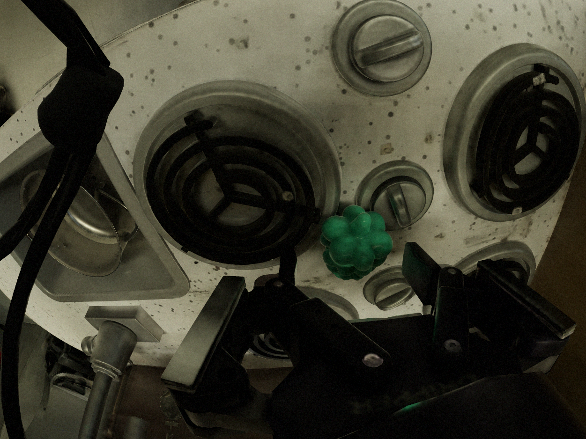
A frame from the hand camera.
(1) What is the distance between the camera and the stove knob at (389, 36)? No need to be exact.
Solution: 0.11m.
(2) How far does the camera sit from the faucet at (92, 406)? No need to be exact.
Solution: 0.19m.
(3) Work out how far the spot at (436, 353) is from the camera's viewpoint. No need to be exact.
Solution: 0.07m.
(4) Depth reading at the spot at (458, 337)? No need to be exact.
Solution: 0.07m.
(5) Depth to the spot at (92, 356), please. No need to be exact.
Solution: 0.22m.
(6) Could you estimate how far the spot at (315, 258) is from the camera? No need to be exact.
Solution: 0.21m.
(7) Please tell me the depth of the spot at (563, 393) as seen from the camera. No need to be exact.
Solution: 0.16m.
